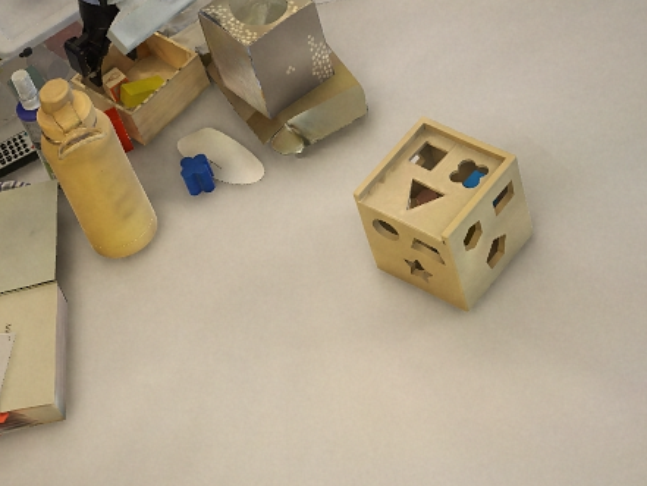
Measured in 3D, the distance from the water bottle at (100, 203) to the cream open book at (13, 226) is 17 centimetres.
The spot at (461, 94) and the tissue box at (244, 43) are 31 centimetres apart.
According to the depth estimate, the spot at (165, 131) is 231 centimetres from the camera.
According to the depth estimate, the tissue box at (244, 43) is 211 centimetres from the camera.
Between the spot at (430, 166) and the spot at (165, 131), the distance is 43 centimetres.
